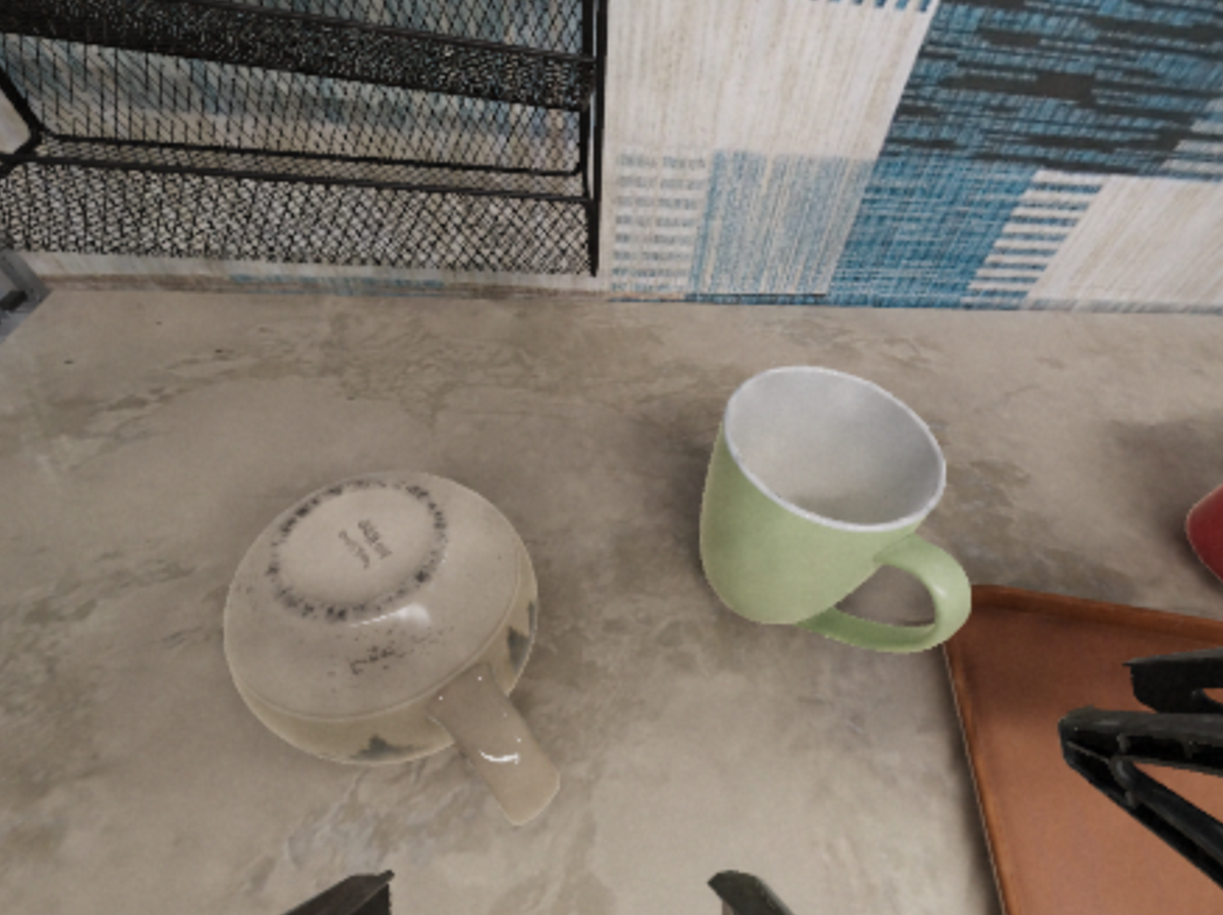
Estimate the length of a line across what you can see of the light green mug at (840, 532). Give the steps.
True size ≈ 11.1 cm
Edges: (816, 632), (877, 386)
Apparent size = √((877 − 816)² + (632 − 386)²) = 253 px
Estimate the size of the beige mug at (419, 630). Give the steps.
True size ≈ 9.4 cm
Edges: (238, 567), (522, 666)
Apparent size = √((522 − 238)² + (666 − 567)²) = 301 px
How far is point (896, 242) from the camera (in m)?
0.47
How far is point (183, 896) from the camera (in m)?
0.18
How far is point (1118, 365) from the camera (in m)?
0.45
